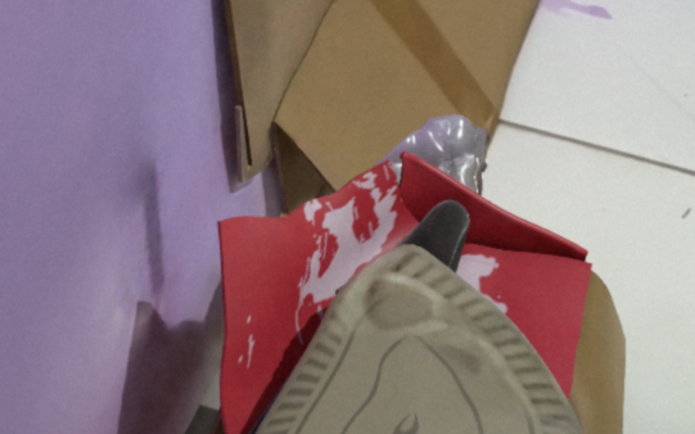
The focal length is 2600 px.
From the viewpoint of this photo, point column 407, row 26 is 2.37m away.
Point column 371, row 132 lies at roughly 2.31m from the camera.
From the lens, point column 267, row 111 is about 2.20m away.
Between point column 18, row 95 and point column 607, row 361, the one that comes first in depth is point column 18, row 95.
distance from point column 18, row 95 to point column 270, row 364 is roughly 0.37m
From the lens, point column 270, row 364 is about 2.01m away.
The distance from point column 607, row 361 to point column 555, row 430 is 0.26m.
The depth of point column 555, row 430 is 1.89m.
